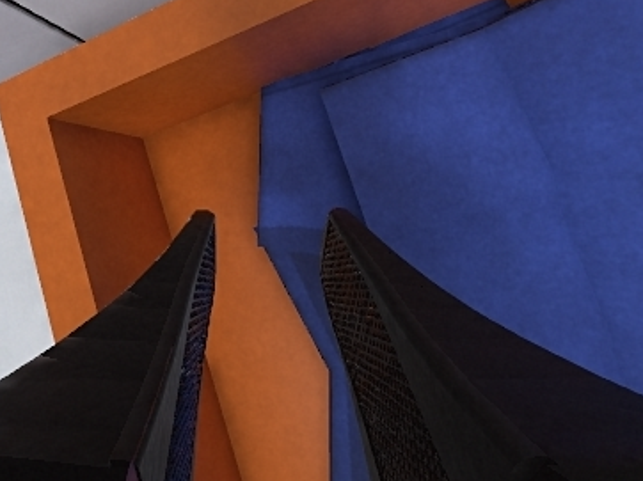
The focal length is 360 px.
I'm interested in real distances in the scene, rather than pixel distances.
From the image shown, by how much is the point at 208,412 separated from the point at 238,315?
1.92 inches

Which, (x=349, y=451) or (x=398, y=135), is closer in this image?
(x=398, y=135)

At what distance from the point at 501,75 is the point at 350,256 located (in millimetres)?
128

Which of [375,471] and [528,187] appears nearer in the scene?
[375,471]

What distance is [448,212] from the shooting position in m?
0.175

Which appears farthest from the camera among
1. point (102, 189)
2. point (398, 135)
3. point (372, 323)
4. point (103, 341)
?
point (398, 135)

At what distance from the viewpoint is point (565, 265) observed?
0.180m

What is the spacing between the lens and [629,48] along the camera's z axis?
0.143 metres

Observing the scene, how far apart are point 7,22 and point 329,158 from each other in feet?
0.578

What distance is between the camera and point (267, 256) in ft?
0.645

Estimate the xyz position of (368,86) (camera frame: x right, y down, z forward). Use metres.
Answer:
(0.019, -0.073, 0.163)

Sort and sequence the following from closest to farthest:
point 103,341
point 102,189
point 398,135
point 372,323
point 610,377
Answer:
point 103,341 → point 372,323 → point 102,189 → point 398,135 → point 610,377

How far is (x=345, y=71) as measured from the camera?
0.557 ft

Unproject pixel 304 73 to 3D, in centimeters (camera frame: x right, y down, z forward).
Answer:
(-1.0, -8.7, 17.2)

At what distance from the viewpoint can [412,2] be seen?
0.455 ft

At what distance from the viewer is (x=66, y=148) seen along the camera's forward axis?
0.121 m

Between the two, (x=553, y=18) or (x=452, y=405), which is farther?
(x=553, y=18)

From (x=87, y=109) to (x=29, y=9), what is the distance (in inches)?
3.23

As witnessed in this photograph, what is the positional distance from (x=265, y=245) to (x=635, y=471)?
160mm

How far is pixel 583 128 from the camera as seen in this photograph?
0.160 metres

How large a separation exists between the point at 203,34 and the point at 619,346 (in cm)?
20.2

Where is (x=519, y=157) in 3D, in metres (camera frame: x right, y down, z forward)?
(0.078, -0.039, 0.170)

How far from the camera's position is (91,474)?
0.031m
